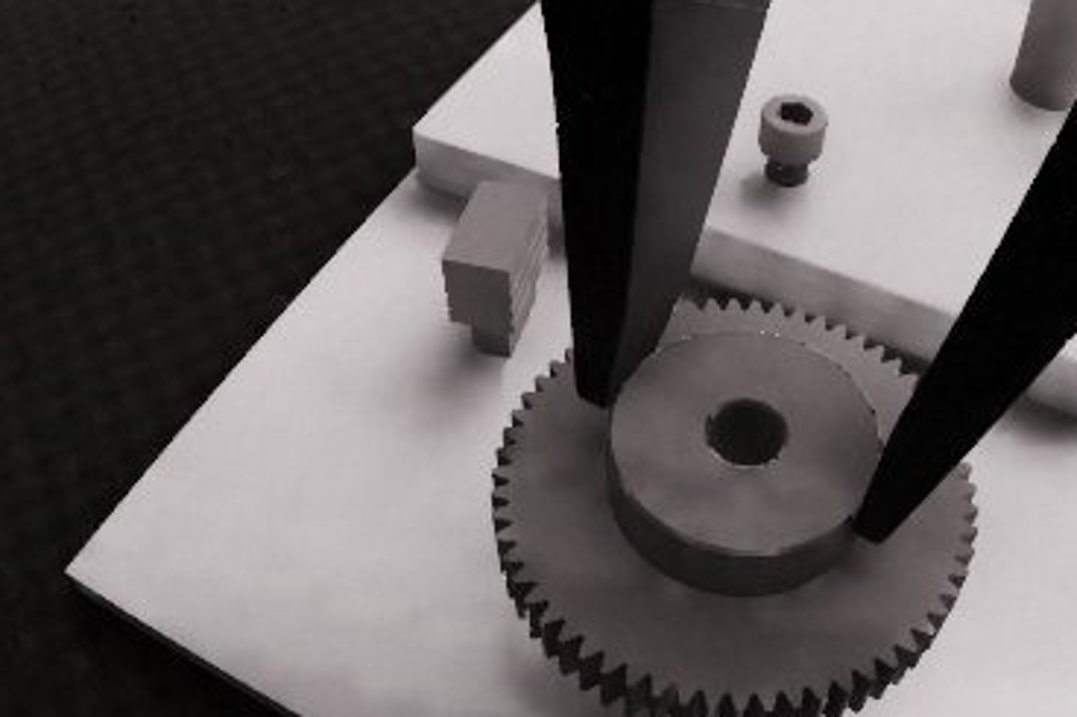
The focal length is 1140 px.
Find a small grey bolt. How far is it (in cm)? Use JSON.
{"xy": [788, 136], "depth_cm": 20.6}
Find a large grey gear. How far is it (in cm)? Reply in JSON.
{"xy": [753, 589], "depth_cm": 13.1}
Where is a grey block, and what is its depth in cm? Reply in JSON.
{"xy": [516, 256], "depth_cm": 19.1}
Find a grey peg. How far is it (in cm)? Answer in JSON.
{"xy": [1043, 59], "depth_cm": 22.5}
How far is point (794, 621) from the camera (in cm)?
13.0
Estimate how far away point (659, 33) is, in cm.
11.6
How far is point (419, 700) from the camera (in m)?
0.168
